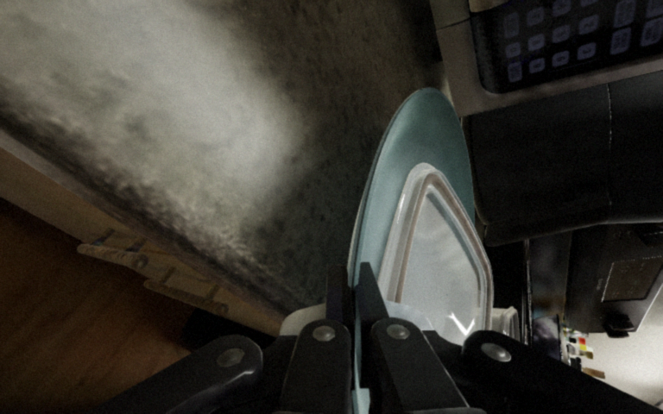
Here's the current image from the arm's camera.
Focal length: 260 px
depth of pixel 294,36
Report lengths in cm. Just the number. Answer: 12.4
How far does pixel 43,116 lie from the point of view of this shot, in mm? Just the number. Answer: 58
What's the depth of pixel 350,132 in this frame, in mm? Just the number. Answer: 159
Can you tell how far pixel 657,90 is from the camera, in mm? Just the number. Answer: 278
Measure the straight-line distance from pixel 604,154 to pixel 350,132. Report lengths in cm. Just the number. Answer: 35.2
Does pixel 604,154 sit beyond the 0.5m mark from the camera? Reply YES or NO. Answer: NO.
